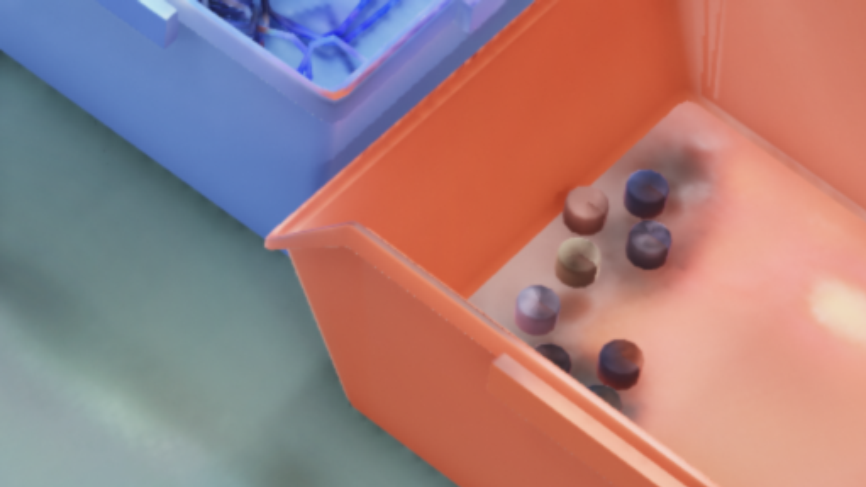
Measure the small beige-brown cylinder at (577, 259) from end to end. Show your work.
True span: about 1.0 cm
Edge pixels: (572, 287), (582, 237)
Apparent span = sqrt((582 - 572)^2 + (287 - 237)^2) = 51 px
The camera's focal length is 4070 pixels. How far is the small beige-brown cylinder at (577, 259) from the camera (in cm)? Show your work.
Distance from the camera = focal length * true span / apparent span = 4070 * 1.0 / 51 = 79.8 cm
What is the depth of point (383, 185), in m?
0.797
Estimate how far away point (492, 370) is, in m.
0.744
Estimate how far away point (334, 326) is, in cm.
79.0
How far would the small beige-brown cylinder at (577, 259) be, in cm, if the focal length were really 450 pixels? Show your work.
Distance from the camera = focal length * true span / apparent span = 450 * 1.0 / 51 = 8.8 cm
